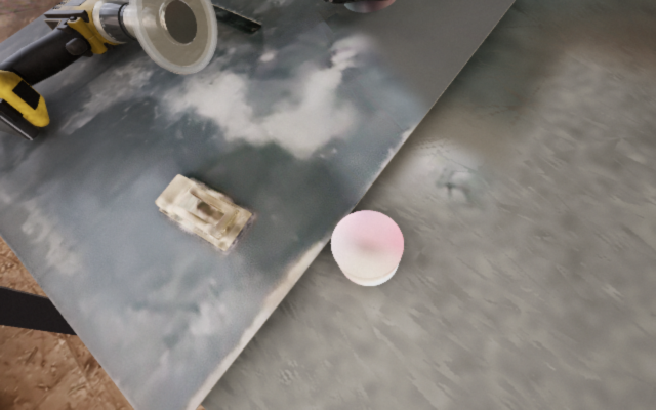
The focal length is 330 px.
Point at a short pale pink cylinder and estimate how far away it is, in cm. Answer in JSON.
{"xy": [366, 259], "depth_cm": 23.8}
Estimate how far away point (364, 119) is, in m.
0.306
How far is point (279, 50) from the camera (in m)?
0.371
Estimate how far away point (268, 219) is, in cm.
27.2
